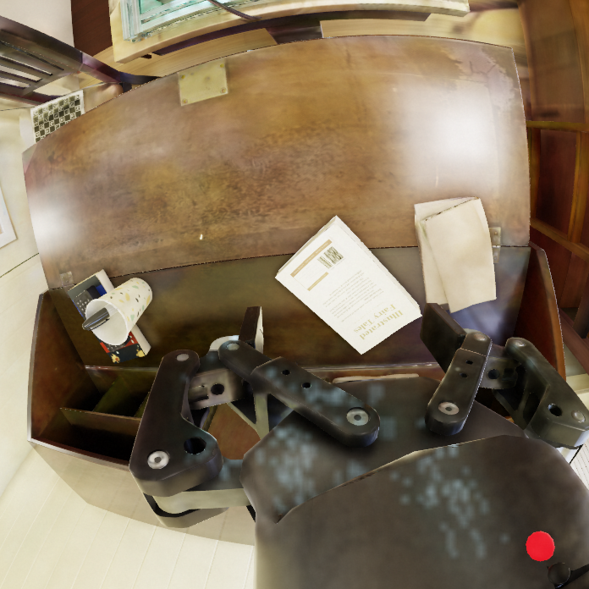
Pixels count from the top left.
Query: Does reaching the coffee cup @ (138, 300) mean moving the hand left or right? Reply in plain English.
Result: Should be left.
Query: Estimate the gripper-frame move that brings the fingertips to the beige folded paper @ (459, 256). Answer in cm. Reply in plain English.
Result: The fingertips will meet the beige folded paper @ (459, 256) after a gripper-frame move of 23.4 cm right, 2.5 cm down and 26.6 cm forward.
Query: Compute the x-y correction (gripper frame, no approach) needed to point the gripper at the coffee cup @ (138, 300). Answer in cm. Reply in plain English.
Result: To line the gripper up with the coffee cup @ (138, 300) in its own frame, it should move 28.0 cm left and 11.2 cm down.
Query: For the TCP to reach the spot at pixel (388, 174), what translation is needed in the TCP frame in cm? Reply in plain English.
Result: The move is 11.5 cm right, 8.4 cm up and 29.2 cm forward.
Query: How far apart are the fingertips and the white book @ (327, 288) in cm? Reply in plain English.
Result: 30.1 cm.
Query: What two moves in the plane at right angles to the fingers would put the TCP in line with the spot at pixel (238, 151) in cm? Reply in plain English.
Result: 10.1 cm left and 11.7 cm up.
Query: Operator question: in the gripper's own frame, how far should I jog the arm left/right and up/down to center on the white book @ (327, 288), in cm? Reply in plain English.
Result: The in-plane displacement from the gripper axis to the white book @ (327, 288) amounts to 3.1 cm right and 9.0 cm down.
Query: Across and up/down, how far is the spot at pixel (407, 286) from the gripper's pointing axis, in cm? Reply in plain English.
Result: To center the spot at pixel (407, 286) on the tool axis, the gripper moves 16.1 cm right and 8.4 cm down.
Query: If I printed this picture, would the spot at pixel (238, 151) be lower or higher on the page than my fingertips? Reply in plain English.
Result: In the picture, the spot at pixel (238, 151) appears higher than the fingertips.
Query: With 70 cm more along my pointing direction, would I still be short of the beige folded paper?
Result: nope
